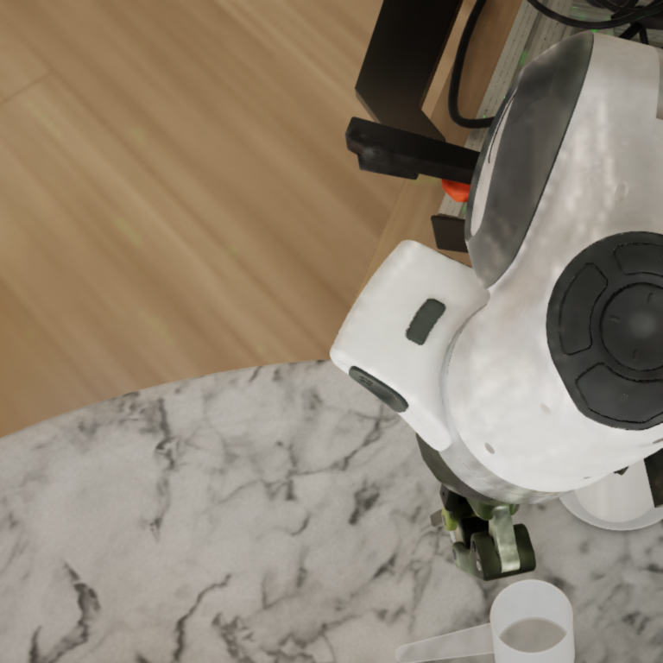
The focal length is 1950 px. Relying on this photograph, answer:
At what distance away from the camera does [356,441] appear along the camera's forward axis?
1241 millimetres

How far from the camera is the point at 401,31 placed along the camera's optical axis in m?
1.472

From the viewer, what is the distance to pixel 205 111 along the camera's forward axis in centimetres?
242.7

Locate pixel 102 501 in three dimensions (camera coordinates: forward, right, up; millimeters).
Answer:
(1238, -145, -108)

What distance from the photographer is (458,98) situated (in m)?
1.431

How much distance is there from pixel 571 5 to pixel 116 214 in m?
1.029

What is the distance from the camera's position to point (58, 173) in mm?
2399

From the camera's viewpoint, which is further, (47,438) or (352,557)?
(47,438)

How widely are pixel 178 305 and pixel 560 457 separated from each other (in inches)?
60.56

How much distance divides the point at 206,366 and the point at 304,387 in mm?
943

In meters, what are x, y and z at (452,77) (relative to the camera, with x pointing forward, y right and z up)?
(1.410, 0.088, 0.184)

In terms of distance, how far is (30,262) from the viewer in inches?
91.45

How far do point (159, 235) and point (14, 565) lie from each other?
1134 mm

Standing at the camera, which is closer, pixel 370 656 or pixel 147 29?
pixel 370 656

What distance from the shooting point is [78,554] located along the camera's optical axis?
121.8 cm

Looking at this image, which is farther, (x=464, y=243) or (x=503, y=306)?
(x=464, y=243)

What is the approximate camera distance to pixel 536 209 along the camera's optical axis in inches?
29.49
